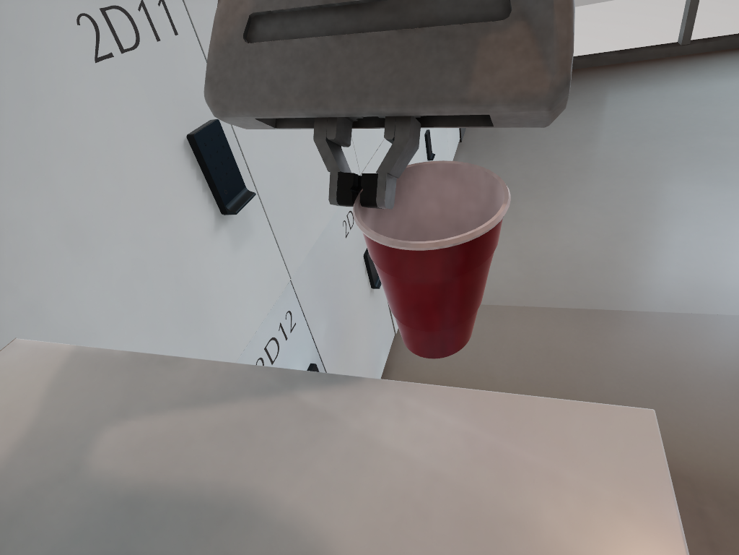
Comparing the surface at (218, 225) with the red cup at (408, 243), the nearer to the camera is the red cup at (408, 243).
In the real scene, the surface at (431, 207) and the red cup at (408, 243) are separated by 0.083 m, point to point.
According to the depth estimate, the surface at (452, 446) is 0.180 m from the camera.
